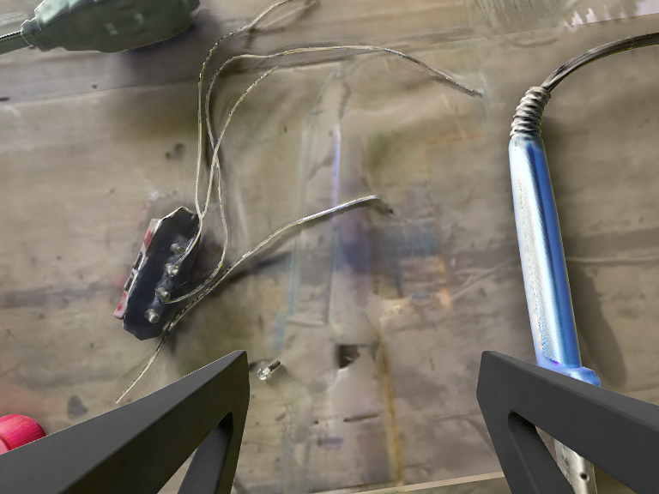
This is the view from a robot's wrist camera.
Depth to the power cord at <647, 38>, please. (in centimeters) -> 14.5
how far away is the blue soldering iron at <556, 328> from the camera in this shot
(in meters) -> 0.128
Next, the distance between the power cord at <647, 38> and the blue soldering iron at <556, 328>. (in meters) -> 0.132
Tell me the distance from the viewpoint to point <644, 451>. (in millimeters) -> 42
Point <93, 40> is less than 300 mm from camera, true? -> Yes
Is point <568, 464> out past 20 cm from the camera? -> No
